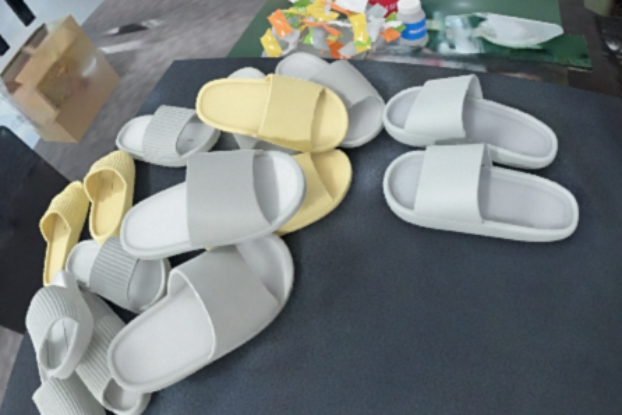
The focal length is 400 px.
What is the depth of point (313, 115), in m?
0.548
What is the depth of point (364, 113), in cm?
60.4
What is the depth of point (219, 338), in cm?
42.4
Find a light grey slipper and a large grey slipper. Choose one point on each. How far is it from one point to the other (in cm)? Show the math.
Light grey slipper: pixel (505, 213), depth ~ 46.8 cm
Large grey slipper: pixel (180, 329), depth ~ 47.0 cm
Offset across the image ~ 43.1 cm
Depth offset = 47.0 - 46.8 = 0.2 cm
Distance = sqrt(offset across the image**2 + depth offset**2) = sqrt(43.1**2 + 0.2**2) = 43.1 cm
